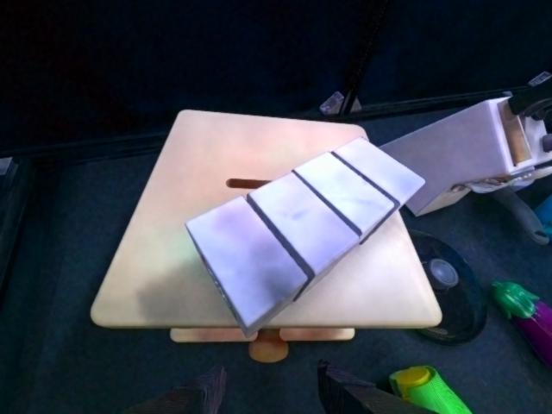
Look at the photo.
(1) How far does the camera sit from the surface at <241, 46>, in millimeters? Number only.
Solution: 248
(2) the purple vegetable at <537, 338> or the white block at <337, 178> nearer to camera
Solution: white block
(3) Work out how far the purple vegetable at <537, 338> is from the white block at <337, 178>. Measure in millimeters. Number only.
Solution: 259
(4) Of the surface at <314, 244> and the surface at <36, 373>, which is a longer way from the camera?
Solution: surface at <36, 373>
(5) What's the depth to the surface at <447, 53>, in millimeters? Number only.
Solution: 367
(6) Distance from camera: which is greater, the surface at <545, 16> or the surface at <313, 277>?
Solution: surface at <545, 16>
(7) I'm wondering how far the surface at <447, 53> is from the surface at <69, 278>. Measure in millimeters. Number only.
Solution: 609
(8) How much is the distance from the surface at <241, 46> to the surface at <545, 16>, in millimeters? Number only.
Solution: 568
